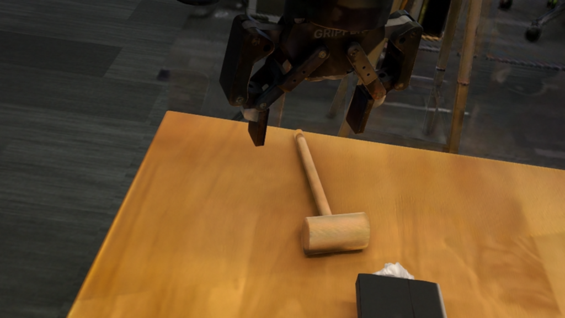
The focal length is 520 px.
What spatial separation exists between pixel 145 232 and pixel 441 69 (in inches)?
56.56

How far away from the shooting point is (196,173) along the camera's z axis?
0.60 m

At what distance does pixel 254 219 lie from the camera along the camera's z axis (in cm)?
55.3

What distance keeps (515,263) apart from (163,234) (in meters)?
0.37

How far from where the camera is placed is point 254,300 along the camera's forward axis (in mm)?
476

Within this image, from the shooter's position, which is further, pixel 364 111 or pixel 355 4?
pixel 364 111

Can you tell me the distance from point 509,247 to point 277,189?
26.1 cm

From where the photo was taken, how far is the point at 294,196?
0.59 metres

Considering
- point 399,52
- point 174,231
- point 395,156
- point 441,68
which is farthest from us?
point 441,68

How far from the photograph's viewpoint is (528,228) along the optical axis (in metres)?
0.59

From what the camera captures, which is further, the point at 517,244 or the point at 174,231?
the point at 517,244

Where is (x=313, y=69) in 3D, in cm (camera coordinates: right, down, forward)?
(2.2, -6.4, 36.9)

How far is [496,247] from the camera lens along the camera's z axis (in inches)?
22.10

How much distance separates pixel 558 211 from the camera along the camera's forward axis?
618 millimetres

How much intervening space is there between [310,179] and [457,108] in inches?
39.47

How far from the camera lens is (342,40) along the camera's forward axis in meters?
0.37

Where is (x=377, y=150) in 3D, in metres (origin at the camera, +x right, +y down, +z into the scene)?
(0.122, -0.011, 0.670)
